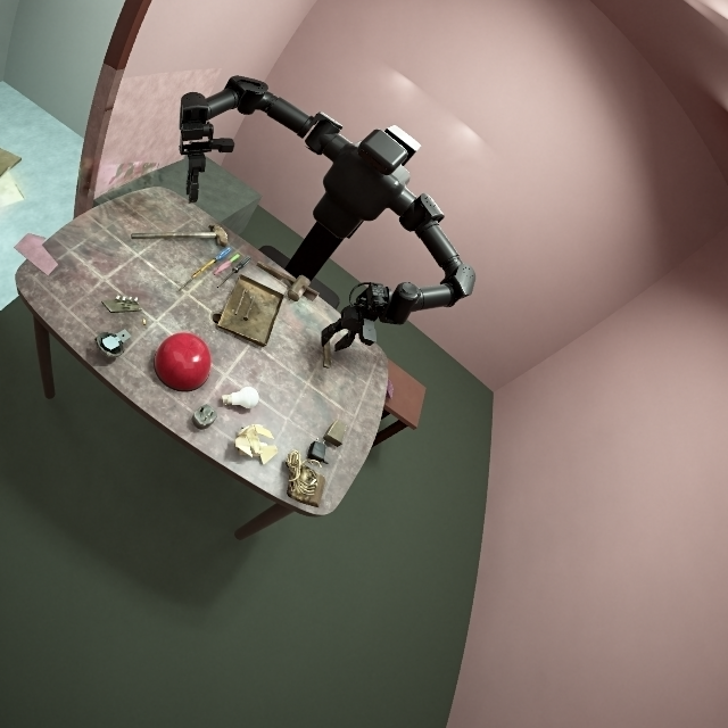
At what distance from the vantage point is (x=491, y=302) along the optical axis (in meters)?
2.77

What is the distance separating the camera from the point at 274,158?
2.46 m

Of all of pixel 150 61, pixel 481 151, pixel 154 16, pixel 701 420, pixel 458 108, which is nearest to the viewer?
pixel 154 16

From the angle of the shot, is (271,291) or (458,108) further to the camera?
(458,108)

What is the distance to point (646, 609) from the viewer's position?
107.2 cm

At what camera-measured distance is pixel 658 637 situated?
0.93 m

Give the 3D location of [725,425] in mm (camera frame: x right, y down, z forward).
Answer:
(1793, 308, 1229)

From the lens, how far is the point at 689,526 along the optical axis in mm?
1142

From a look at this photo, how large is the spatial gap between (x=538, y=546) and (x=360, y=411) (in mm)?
1534

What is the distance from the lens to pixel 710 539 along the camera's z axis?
1.01 metres

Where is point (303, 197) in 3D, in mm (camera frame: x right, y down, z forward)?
(-460, -1259, 2620)

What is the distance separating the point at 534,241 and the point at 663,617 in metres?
2.38

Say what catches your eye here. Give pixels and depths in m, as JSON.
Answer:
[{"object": "red dome", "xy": [191, 360], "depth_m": 0.863}, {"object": "metal tray", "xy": [262, 303], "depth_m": 1.204}]

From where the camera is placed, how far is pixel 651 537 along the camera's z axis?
1294 mm

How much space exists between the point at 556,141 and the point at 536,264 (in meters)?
0.91

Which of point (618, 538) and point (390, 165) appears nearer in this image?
point (390, 165)

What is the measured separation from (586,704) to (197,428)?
193.7cm

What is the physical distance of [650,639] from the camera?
95.3 centimetres
